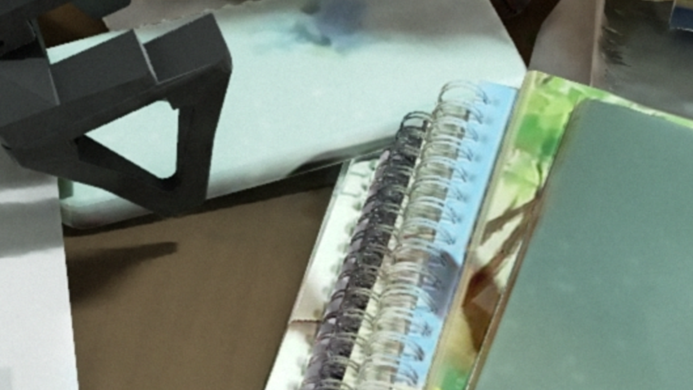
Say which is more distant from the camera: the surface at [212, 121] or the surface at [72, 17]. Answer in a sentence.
The surface at [72, 17] is further away.
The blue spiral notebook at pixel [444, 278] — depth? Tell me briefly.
Roughly 459 mm.
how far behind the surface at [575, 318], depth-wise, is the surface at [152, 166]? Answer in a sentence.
It's 85 mm farther away.
